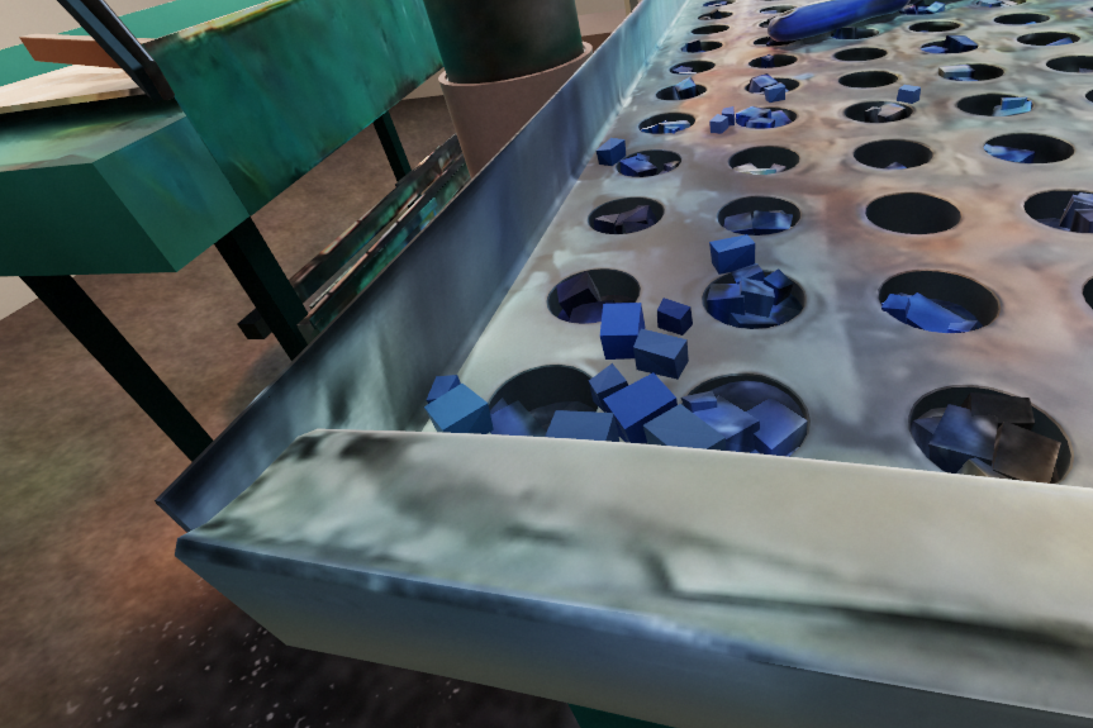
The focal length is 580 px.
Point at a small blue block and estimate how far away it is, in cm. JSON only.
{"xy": [649, 351], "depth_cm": 16.7}
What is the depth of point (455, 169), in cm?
106.9
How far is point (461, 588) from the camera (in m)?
0.086
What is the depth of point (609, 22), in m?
1.879
